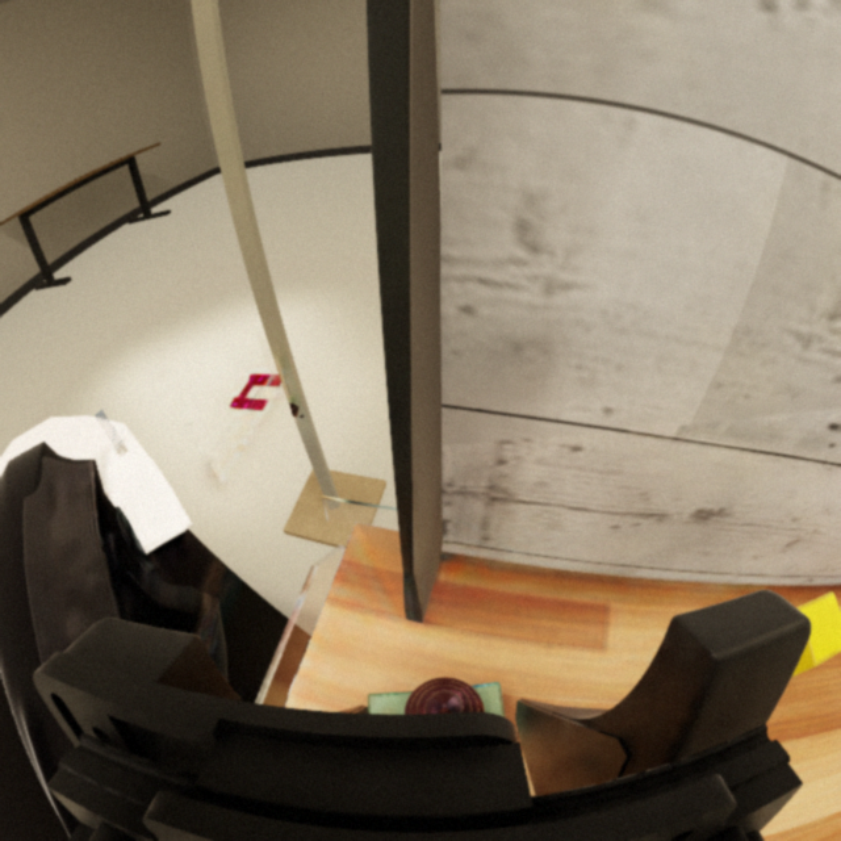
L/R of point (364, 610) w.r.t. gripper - left
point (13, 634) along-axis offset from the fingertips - 2 inches
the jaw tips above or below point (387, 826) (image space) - above
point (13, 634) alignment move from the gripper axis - left 14 inches and down 3 inches
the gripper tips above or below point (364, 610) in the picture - below
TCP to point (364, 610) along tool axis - 4 inches
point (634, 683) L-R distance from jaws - right 4 inches
